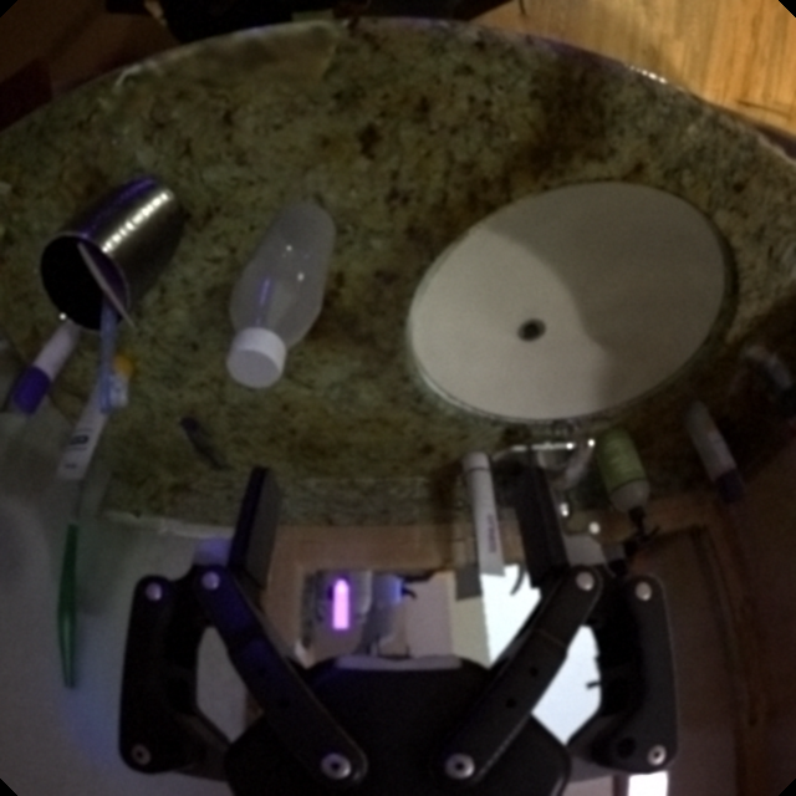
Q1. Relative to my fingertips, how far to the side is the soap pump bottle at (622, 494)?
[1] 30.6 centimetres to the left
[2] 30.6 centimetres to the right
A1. 2

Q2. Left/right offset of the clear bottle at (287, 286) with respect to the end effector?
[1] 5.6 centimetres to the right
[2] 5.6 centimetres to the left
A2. 2

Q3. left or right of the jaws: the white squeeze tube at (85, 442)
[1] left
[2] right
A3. 1

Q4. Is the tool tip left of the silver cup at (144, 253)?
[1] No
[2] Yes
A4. 1

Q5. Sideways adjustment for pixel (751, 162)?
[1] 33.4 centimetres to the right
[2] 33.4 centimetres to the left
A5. 1

